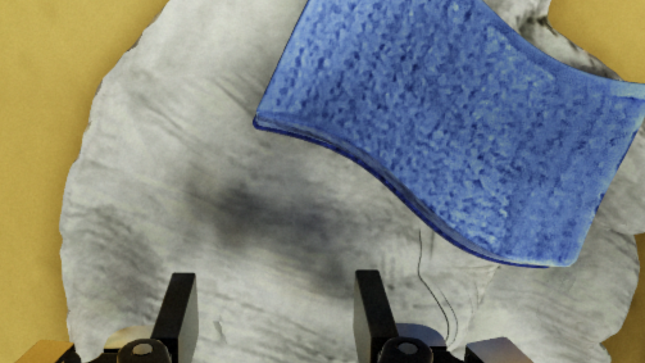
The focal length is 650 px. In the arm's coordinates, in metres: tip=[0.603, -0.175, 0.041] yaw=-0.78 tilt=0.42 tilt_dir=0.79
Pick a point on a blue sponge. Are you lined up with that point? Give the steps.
Blue sponge: at (441, 112)
Going straight down, the gripper lands at: (274, 289)
Offset right in the image ≈ 0.051 m
Offset up in the image ≈ 0.057 m
Image right, in the arm's axes = (cos(yaw), sin(yaw)) = (cos(-0.78), sin(-0.78)) = (0.711, -0.703)
Image up, in the arm's axes = (-sin(yaw), cos(yaw)) = (0.703, 0.711)
Move = offset right · image right + offset up · image up = 0.051 · (0.711, -0.703) + 0.057 · (0.703, 0.711) = (0.076, 0.005) m
Target = tip + move = (0.603, -0.175) + (0.076, 0.005) = (0.679, -0.170) m
Distance to move = √(0.076² + 0.005²) = 0.076 m
Lined up (within 0.02 m)? 0.076 ≥ 0.02, so no
